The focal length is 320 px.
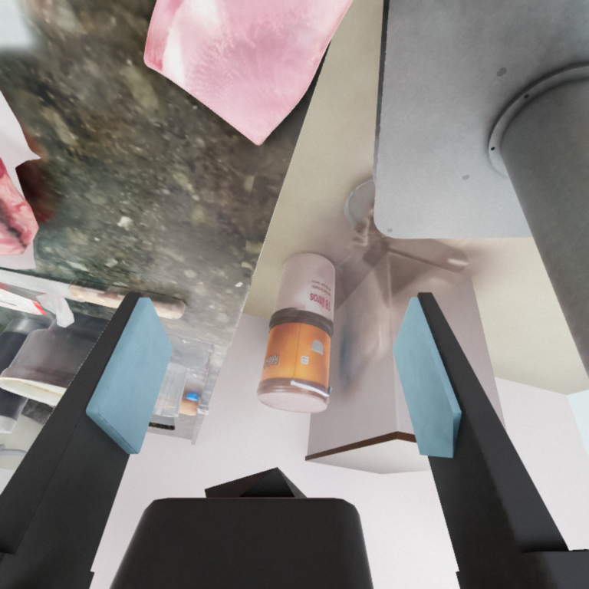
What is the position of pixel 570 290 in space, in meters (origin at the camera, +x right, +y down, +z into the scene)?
(0.320, -0.005, 0.371)

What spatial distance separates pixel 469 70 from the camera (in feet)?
1.620

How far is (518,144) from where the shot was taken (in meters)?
0.503

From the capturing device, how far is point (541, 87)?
0.490 m

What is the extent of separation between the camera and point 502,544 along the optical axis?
0.200 feet

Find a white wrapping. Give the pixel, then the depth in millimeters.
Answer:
(15, 140), 223 millimeters

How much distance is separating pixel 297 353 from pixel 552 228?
0.943 m

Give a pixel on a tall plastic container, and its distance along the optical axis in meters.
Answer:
(305, 352), 1.249 meters

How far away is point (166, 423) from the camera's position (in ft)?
4.851

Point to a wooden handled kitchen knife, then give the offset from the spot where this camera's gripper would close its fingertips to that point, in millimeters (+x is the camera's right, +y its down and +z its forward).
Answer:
[79, 289], offset (-256, -16, 276)

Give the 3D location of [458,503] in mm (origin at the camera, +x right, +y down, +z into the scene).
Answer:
(40, 50, 77)

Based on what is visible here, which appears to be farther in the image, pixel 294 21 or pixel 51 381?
pixel 51 381

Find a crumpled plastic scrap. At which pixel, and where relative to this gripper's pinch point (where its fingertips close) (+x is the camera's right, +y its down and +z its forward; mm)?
(63, 308), offset (-304, 8, 316)

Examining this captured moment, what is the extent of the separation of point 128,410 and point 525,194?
576mm

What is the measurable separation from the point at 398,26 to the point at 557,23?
0.695 feet

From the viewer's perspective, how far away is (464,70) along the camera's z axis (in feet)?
1.625

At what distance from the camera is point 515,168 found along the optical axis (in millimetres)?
506

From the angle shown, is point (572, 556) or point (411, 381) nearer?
point (572, 556)

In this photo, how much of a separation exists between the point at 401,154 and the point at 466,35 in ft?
0.635

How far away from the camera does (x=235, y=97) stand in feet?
0.607

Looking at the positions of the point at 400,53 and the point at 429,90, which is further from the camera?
the point at 429,90
